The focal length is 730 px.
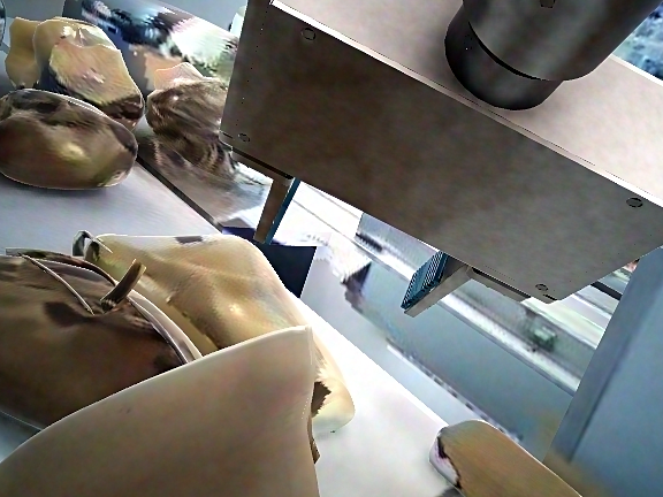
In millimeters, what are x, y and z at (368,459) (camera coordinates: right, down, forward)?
(51, 288, 1000)

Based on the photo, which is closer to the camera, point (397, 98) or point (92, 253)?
point (397, 98)

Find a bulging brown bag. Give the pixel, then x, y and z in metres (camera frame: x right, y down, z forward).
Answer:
(36,373), at (-0.329, 0.139, 0.816)

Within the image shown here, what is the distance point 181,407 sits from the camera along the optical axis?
1.624 ft

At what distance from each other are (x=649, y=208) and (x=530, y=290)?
7.5 cm

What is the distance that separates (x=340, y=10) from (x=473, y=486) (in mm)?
877

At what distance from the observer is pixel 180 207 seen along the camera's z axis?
66.46 inches

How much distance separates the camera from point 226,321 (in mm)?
947

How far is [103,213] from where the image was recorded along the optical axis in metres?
1.504

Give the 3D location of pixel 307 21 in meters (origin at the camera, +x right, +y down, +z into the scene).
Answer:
(-0.006, -0.063, 0.202)

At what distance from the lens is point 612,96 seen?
0.723 feet

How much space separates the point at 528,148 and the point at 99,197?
4.874ft

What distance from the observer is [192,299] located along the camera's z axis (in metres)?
0.989

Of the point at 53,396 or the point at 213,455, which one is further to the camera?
the point at 53,396

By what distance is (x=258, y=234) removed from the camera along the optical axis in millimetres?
358

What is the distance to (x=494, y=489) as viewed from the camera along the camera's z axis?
3.119ft

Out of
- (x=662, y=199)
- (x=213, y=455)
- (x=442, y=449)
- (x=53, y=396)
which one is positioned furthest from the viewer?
(x=442, y=449)

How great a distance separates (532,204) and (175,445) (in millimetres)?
303
